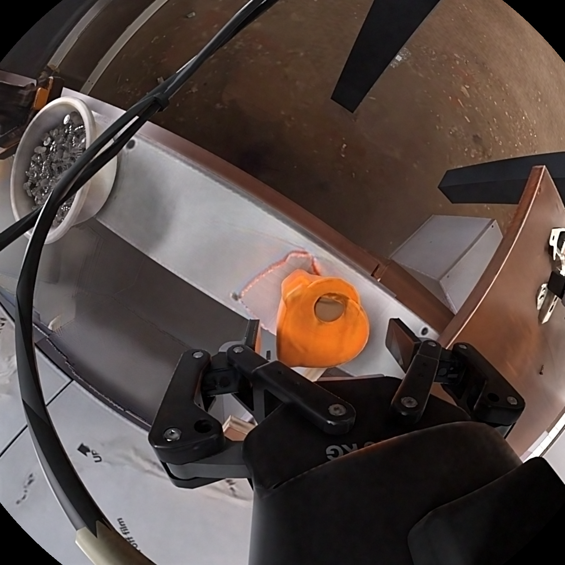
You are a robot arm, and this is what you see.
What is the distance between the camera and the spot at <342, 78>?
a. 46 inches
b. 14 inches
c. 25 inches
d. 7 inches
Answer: c.
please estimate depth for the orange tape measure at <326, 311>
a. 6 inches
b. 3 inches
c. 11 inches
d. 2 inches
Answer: a.
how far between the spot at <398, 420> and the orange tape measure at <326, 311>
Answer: 4 inches
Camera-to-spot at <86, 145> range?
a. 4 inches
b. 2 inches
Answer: a.
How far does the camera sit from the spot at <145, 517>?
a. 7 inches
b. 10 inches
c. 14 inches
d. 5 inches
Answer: d.
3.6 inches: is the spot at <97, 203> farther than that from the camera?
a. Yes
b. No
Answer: a.
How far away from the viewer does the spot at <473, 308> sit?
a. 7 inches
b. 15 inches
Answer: a.
